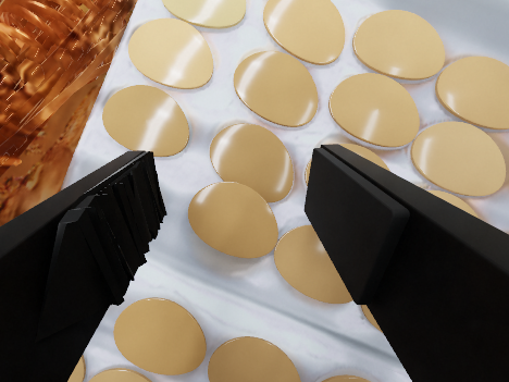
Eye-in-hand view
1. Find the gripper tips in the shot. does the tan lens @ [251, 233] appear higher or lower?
Lower
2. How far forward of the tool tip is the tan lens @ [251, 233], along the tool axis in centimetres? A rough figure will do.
1 cm
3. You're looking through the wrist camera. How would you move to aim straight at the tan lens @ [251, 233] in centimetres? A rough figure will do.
1 cm right, then 3 cm down
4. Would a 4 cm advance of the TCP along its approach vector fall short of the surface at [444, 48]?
Yes
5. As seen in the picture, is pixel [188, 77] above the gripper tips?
Yes
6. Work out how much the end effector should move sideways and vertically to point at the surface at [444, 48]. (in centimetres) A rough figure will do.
12 cm right, then 5 cm up
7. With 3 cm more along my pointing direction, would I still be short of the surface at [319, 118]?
Yes
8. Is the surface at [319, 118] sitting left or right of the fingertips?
Right
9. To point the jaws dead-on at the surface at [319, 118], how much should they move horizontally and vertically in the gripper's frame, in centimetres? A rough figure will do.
5 cm right, then 2 cm up
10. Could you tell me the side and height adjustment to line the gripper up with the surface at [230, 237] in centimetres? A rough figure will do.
0 cm left, then 3 cm down
